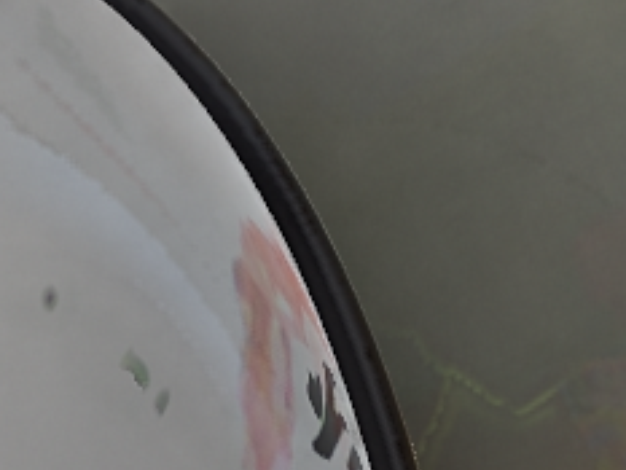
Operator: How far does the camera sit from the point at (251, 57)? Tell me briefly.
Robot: Close to 166 mm.
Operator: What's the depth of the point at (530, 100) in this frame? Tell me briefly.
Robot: Approximately 137 mm.
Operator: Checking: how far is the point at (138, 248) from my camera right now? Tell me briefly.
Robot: Maybe 142 mm.
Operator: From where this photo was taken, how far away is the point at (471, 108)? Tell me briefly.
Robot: Close to 142 mm.
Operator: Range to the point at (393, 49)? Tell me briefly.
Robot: Looks like 151 mm.
